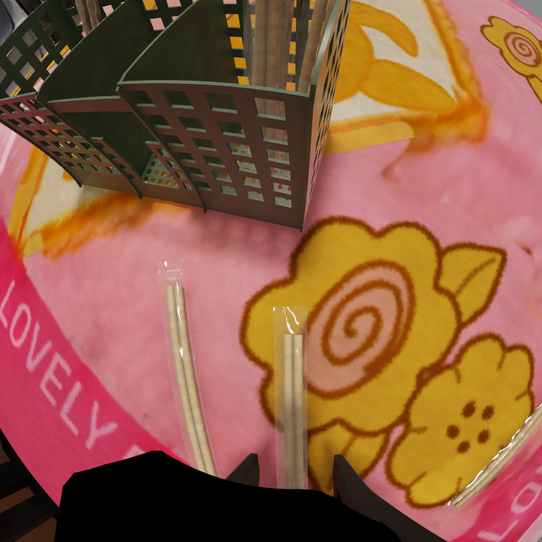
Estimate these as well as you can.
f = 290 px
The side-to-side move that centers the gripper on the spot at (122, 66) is 3.7 inches left.
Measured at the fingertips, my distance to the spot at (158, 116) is 6.0 inches.
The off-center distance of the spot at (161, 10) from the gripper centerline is 2.9 inches left.
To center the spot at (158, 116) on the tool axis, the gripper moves 2.1 inches left and 5.6 inches up.
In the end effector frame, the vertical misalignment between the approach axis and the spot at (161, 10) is 8.6 inches up.
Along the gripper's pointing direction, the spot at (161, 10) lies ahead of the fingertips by 1.1 inches.
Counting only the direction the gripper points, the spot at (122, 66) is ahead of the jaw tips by 1.3 inches.
